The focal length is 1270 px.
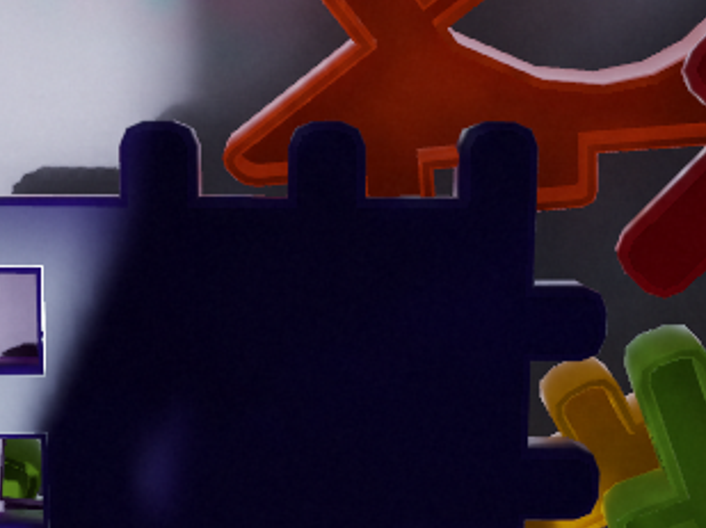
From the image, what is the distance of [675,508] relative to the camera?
0.115 meters

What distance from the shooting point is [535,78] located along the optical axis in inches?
4.14

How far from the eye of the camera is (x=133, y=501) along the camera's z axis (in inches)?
4.22

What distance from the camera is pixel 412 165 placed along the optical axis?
11.1cm

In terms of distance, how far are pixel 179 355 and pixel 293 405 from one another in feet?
0.035

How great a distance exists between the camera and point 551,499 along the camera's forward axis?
109 mm

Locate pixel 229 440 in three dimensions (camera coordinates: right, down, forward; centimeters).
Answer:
(-1.1, 1.5, 10.7)

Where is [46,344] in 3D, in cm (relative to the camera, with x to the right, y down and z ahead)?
(-2.6, 0.7, 10.6)

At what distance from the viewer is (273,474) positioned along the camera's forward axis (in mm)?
107

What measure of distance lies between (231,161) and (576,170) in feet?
0.097

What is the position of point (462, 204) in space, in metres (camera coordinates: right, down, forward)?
(0.009, -0.005, 0.106)

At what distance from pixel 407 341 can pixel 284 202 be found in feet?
0.051

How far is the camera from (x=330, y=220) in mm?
106

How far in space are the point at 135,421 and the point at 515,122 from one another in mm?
40

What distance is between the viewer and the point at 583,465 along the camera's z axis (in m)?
0.108

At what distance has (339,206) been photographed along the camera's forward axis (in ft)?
0.346
